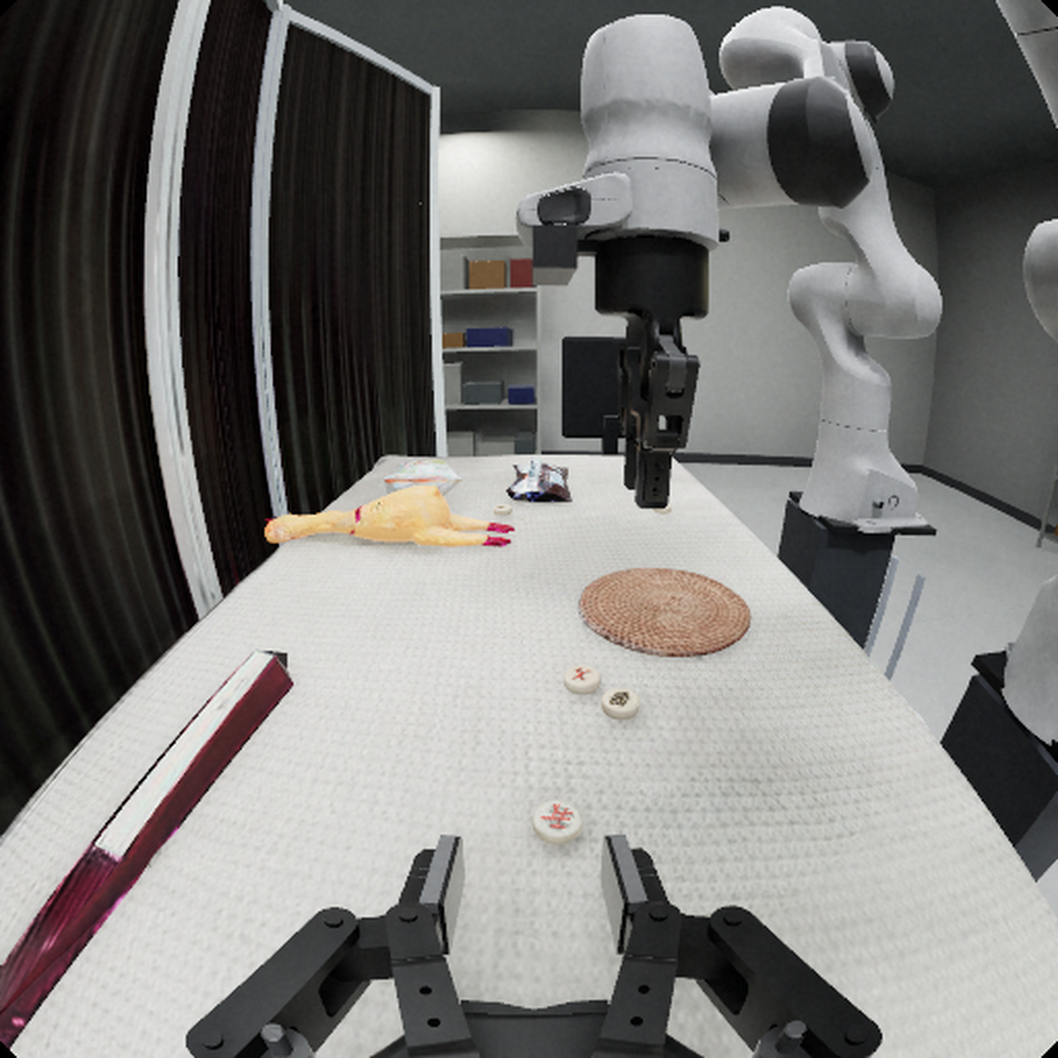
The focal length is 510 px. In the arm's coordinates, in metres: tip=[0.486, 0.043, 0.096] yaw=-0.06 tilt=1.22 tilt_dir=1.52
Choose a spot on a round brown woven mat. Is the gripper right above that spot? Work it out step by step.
Round brown woven mat: pixel (672, 614)
Going straight down, the gripper lands at: (532, 947)
Error right in the image ≈ 0.122 m
Error up in the image ≈ 0.280 m
Image right, in the arm's axes = (cos(yaw), sin(yaw)) = (cos(-0.06), sin(-0.06)) = (0.998, -0.060)
Image up, in the arm's axes = (-sin(yaw), cos(yaw)) = (0.060, 0.998)
Move = error right × image right + error up × image up = 0.122 × (0.998, -0.060) + 0.280 × (0.060, 0.998) = (0.139, 0.272) m
New position = tip + move = (0.486, 0.043) + (0.139, 0.272) = (0.625, 0.315) m
Length of the move = √(0.139² + 0.272²) = 0.305 m
Lined up (within 0.02 m)? 0.305 ≥ 0.02, so no
